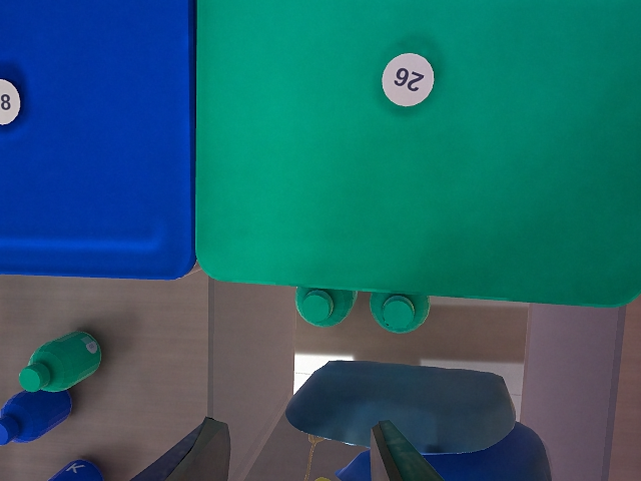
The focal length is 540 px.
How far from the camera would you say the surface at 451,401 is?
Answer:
It's about 8.2 inches away.
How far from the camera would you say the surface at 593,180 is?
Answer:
It's about 5.3 inches away.
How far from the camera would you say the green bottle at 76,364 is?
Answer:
It's about 11.0 inches away.
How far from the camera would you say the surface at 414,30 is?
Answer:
It's about 5.5 inches away.
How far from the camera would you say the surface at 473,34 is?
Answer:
It's about 5.4 inches away.
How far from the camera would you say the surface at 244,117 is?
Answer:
It's about 5.9 inches away.
